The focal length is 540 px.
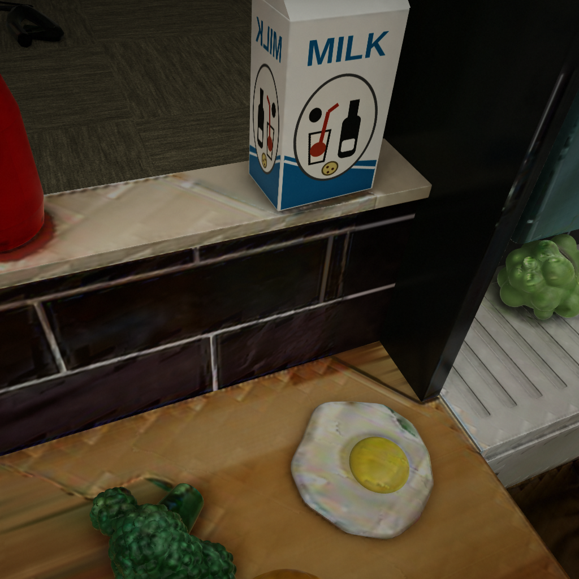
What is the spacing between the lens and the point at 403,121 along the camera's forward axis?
0.834 feet

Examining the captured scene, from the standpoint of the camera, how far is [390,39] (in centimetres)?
19.1

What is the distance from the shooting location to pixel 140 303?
9.09 inches

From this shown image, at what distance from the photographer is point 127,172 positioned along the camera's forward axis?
1.421 m

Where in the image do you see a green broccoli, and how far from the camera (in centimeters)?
(158, 546), 20.2 centimeters

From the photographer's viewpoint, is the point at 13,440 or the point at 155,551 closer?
the point at 155,551

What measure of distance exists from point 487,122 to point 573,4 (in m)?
0.050

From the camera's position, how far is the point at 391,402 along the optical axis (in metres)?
0.299

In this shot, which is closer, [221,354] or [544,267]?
[221,354]

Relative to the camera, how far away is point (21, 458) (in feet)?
0.860

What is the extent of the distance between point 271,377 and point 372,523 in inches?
3.75

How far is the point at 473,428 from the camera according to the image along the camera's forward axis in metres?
0.290

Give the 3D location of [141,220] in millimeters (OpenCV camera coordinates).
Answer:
(-58, -27, 213)

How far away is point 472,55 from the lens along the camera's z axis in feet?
0.669

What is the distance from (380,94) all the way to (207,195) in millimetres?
80

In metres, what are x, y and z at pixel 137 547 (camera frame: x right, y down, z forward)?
(-0.056, 0.095, 0.200)

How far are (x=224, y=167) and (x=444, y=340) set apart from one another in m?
0.133

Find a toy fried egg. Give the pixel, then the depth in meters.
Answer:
[385, 486], 0.255 meters

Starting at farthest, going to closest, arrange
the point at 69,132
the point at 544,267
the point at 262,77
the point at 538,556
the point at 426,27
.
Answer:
the point at 69,132 > the point at 544,267 > the point at 538,556 > the point at 426,27 > the point at 262,77
